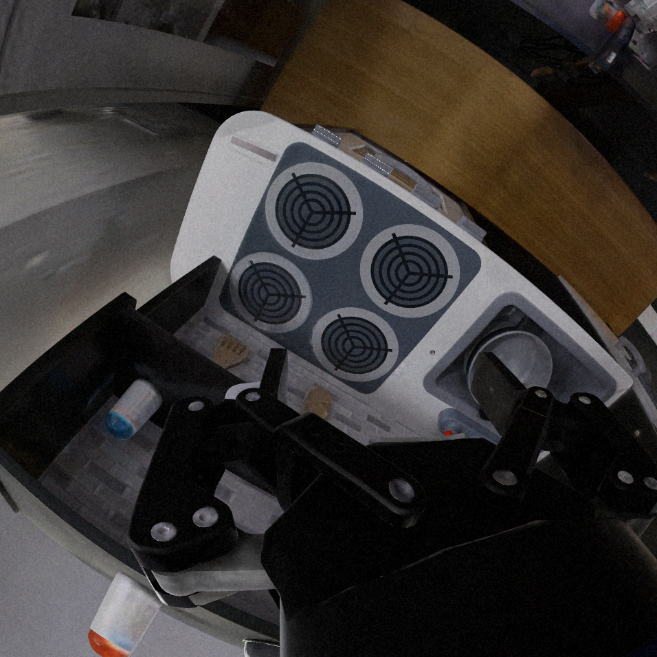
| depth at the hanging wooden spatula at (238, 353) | 18 inches |
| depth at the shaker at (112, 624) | 5 inches |
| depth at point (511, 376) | 5 inches |
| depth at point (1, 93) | 10 inches |
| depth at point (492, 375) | 6 inches |
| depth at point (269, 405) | 4 inches |
